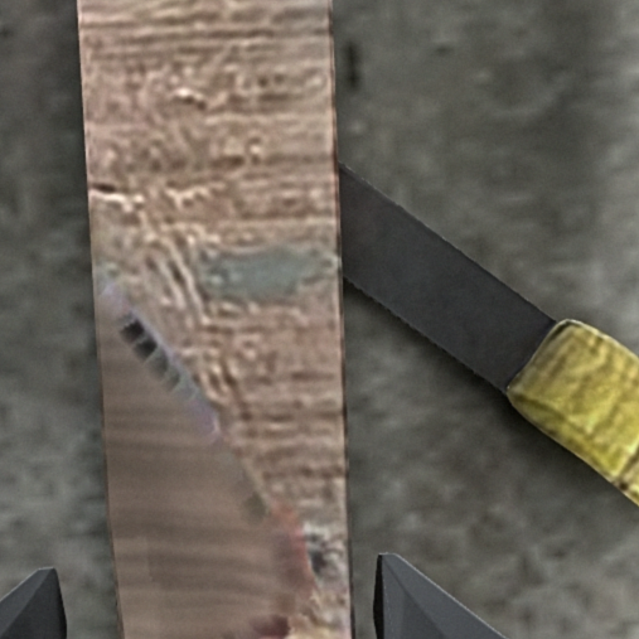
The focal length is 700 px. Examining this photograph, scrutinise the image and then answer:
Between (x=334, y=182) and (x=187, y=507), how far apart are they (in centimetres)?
5.4

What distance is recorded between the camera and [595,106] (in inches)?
5.83

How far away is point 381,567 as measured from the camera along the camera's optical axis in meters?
0.111

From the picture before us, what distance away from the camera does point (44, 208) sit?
13.3 cm

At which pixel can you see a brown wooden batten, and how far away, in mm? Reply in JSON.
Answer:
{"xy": [259, 465], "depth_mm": 105}

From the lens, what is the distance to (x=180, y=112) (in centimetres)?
10.6

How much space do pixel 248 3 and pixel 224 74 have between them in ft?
0.034

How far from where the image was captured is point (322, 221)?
0.107 metres

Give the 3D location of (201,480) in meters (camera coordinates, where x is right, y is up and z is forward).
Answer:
(-0.019, -0.025, 0.105)

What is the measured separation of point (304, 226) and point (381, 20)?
5.7cm

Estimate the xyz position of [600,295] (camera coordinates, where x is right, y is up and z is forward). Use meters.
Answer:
(0.055, 0.004, 0.148)

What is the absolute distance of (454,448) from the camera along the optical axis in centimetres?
14.3

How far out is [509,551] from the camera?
14.4cm

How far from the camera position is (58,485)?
132 mm
